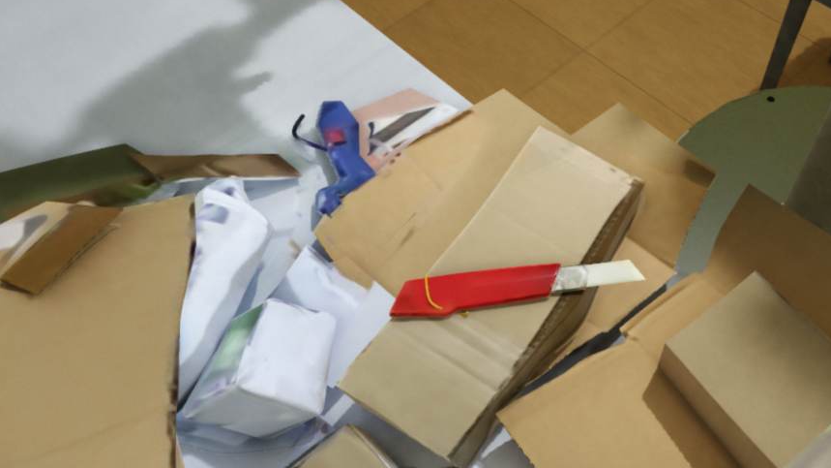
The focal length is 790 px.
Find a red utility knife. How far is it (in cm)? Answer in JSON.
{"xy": [427, 299], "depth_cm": 58.5}
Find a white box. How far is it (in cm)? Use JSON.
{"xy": [245, 386], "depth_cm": 54.6}
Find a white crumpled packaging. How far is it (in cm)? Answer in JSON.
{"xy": [243, 234], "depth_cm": 60.8}
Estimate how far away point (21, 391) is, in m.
0.496
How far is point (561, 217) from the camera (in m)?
0.633
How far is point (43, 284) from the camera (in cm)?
55.5
